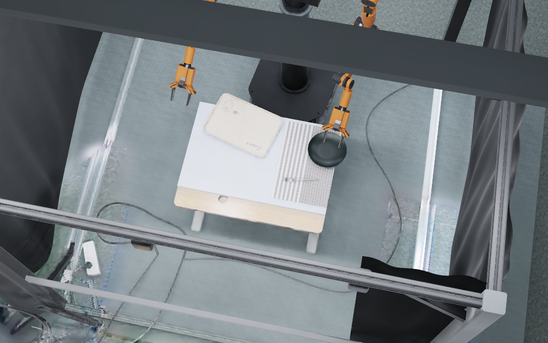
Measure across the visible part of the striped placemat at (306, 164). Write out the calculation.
Real size ≈ 29.5 cm
Edges: (278, 159), (333, 169)
Apparent size = sqrt((333 - 278)^2 + (169 - 159)^2) = 56 px
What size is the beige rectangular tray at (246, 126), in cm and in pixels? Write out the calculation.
Real size ≈ 37.4 cm
Edges: (212, 110), (273, 139)
Apparent size = sqrt((273 - 212)^2 + (139 - 110)^2) = 68 px
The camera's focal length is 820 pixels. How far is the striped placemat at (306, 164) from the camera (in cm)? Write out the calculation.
Distance from the camera = focal length * real size / apparent size = 820 * 29.5 / 56 = 432.0 cm
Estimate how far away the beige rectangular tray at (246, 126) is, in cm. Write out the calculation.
Distance from the camera = focal length * real size / apparent size = 820 * 37.4 / 68 = 451.0 cm
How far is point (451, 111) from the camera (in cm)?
512.1
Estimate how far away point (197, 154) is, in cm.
438.6
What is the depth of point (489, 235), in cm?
276.5
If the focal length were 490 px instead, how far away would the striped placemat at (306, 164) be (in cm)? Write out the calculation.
Distance from the camera = focal length * real size / apparent size = 490 * 29.5 / 56 = 258.1 cm
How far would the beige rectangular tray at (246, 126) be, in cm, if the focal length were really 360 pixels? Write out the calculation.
Distance from the camera = focal length * real size / apparent size = 360 * 37.4 / 68 = 198.0 cm
